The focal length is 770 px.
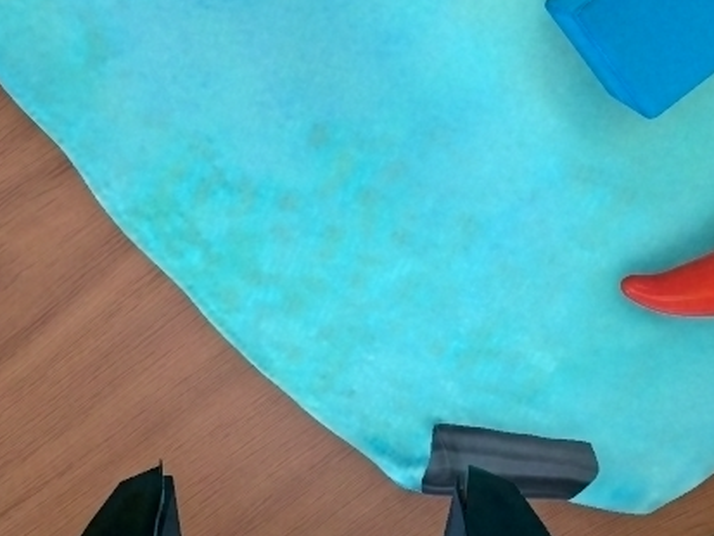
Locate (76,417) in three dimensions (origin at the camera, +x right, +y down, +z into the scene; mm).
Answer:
(-86, 46, 233)

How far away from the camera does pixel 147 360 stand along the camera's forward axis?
22.6 centimetres

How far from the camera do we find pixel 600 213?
21.0cm

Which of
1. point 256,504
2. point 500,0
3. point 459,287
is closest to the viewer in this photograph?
point 500,0

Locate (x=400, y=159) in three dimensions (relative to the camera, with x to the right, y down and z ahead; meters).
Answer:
(0.011, -0.028, 0.203)

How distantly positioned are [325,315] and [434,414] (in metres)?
0.046

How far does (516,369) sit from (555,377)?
0.040 ft

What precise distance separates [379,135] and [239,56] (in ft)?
0.133

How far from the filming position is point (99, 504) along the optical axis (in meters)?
0.245

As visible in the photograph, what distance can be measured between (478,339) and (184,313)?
0.278 feet

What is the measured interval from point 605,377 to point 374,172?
93 mm

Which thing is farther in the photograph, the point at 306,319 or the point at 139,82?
the point at 306,319

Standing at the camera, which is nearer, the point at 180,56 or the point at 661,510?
the point at 180,56

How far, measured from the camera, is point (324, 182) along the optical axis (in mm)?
205

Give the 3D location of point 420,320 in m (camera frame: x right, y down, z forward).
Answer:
(0.018, 0.015, 0.221)

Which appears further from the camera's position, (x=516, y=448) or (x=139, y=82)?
(x=516, y=448)

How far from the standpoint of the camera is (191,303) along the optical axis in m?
0.219

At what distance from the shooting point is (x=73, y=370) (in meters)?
0.227

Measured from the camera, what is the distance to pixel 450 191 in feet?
0.678

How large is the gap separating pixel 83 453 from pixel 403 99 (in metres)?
0.146

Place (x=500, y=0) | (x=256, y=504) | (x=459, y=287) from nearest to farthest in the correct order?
(x=500, y=0) < (x=459, y=287) < (x=256, y=504)

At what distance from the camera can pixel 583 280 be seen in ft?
0.714

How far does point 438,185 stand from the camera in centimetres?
20.6
